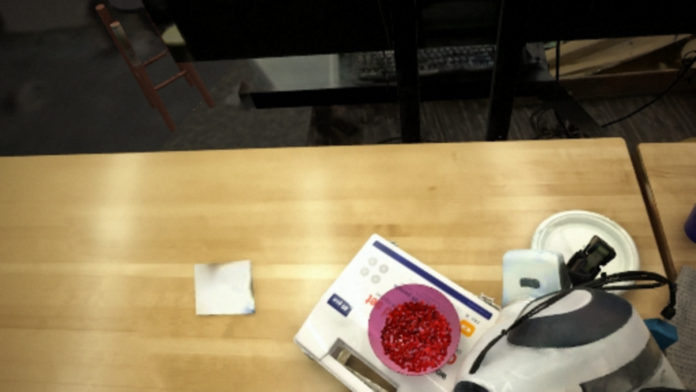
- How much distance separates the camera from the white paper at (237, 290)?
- 33.6 in
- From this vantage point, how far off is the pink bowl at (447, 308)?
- 26.6 in
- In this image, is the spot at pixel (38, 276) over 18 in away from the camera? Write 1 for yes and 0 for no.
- 1
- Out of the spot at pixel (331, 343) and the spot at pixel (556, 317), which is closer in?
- the spot at pixel (556, 317)
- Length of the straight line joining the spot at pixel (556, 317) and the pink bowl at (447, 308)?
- 9.8 in
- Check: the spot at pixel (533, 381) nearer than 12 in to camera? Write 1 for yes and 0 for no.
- 0
